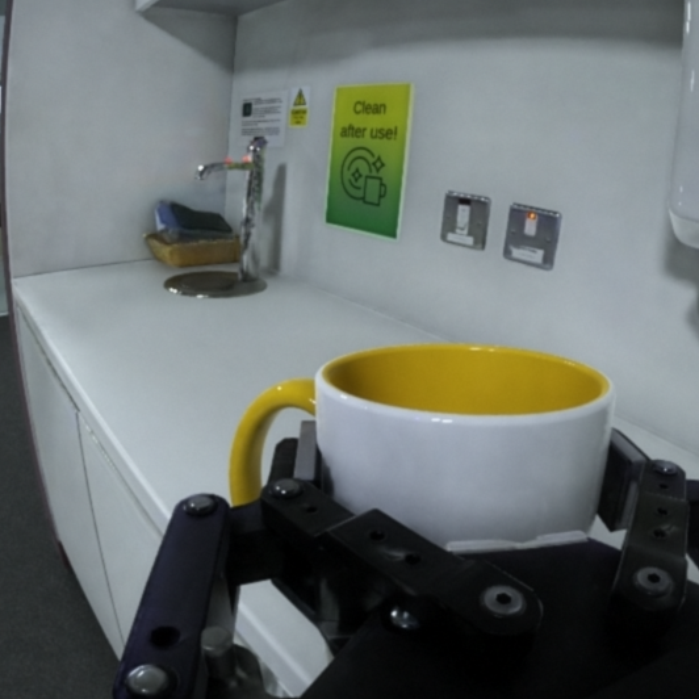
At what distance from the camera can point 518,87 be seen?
0.69 metres

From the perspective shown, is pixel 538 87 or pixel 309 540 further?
pixel 538 87

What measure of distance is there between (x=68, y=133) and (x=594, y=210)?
107.2cm

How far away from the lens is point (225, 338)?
0.77 meters

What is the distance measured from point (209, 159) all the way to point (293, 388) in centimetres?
127.4

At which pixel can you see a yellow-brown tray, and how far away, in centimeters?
(185, 251), 115.2 centimeters

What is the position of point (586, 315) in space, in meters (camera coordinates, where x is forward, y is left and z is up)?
(0.683, -0.333, 0.051)

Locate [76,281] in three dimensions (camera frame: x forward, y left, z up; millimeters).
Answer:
(1015, 585, 155)

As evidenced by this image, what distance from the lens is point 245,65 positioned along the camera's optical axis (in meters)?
1.18

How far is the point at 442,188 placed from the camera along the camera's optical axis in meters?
0.83

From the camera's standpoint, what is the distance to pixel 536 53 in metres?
0.65

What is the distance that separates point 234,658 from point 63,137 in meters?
1.24

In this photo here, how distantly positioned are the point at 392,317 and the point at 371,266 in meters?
0.11

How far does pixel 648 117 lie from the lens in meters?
0.56

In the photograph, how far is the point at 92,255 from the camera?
1144 millimetres

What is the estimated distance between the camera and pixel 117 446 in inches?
18.42

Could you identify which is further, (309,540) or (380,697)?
(309,540)

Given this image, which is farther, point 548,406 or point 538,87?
point 538,87
